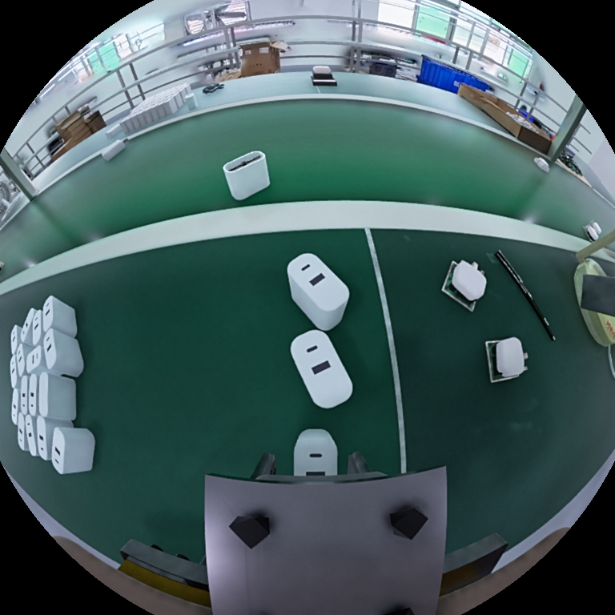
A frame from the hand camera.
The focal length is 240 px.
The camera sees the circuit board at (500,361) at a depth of 153 mm.
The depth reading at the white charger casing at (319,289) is 153 mm.
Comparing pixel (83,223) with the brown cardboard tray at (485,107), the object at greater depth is the brown cardboard tray at (485,107).
